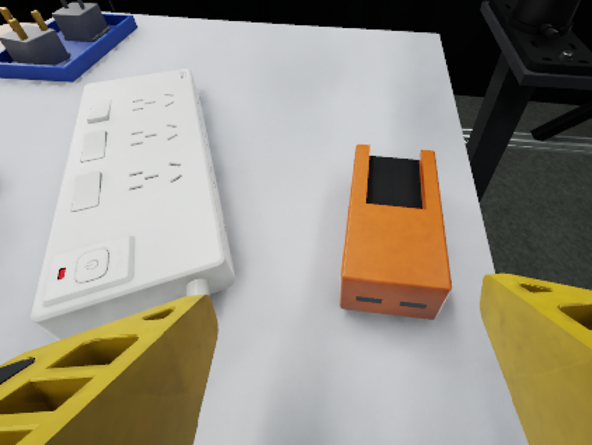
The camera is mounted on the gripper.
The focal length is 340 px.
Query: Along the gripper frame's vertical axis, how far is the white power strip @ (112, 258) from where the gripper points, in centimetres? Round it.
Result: Move the gripper 4 cm down.
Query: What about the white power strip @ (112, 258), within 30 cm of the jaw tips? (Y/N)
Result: Y
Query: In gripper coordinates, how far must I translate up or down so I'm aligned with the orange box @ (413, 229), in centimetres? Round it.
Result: It's 3 cm down in the gripper's frame.
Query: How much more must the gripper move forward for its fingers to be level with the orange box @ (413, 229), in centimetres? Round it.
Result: Roughly 8 cm.
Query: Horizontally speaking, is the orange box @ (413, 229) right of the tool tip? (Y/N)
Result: Y
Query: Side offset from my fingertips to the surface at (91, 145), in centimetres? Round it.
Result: About 17 cm left, I think.
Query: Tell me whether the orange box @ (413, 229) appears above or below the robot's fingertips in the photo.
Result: In the photo, the orange box @ (413, 229) is above the robot's fingertips.
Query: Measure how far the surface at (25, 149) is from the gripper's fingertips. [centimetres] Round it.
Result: Estimated at 31 cm.
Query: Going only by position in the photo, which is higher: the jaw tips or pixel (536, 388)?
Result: In the photo, the jaw tips appear higher than pixel (536, 388).
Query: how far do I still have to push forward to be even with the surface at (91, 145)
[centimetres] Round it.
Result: 15 cm forward.
